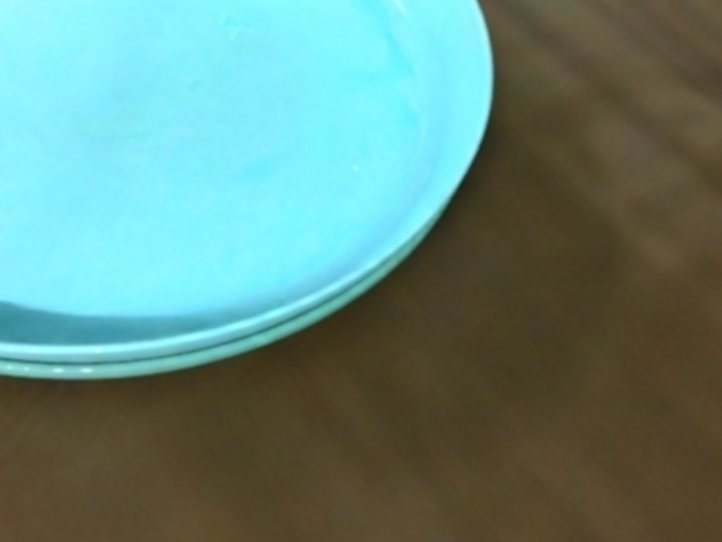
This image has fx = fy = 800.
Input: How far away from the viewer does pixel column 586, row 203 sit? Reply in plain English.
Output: The camera is 8.7 in from pixel column 586, row 203.
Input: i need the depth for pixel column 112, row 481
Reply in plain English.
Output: Somewhere near 6.2 in.
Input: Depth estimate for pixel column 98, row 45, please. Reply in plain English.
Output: About 8.0 in from the camera.
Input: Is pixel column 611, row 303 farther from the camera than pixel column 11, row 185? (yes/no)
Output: Yes.
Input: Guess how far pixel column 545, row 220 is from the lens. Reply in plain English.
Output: About 8.4 in.
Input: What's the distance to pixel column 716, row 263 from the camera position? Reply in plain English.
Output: I'd estimate 8.6 in.
